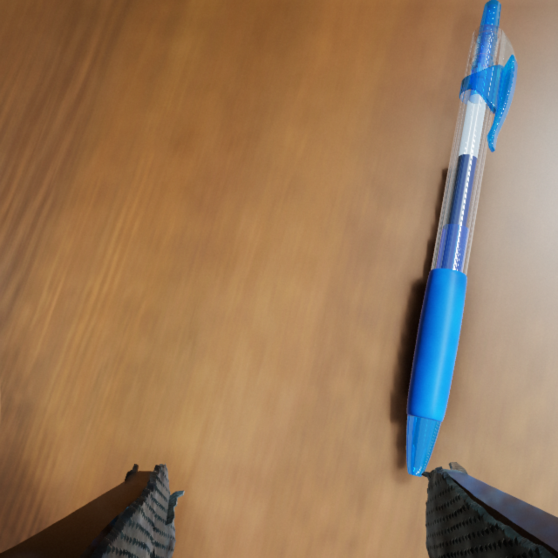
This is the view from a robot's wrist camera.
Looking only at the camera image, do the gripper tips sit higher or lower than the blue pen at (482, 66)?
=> In the camera image, the gripper tips appear lower than the blue pen at (482, 66).
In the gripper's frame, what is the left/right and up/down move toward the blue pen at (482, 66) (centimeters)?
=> To line the gripper up with the blue pen, it should move 5.8 cm right and 7.0 cm up.
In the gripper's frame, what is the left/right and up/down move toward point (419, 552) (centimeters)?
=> To line the gripper up with point (419, 552), it should move 3.4 cm right and 5.7 cm down.
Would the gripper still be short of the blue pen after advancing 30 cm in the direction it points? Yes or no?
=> No.
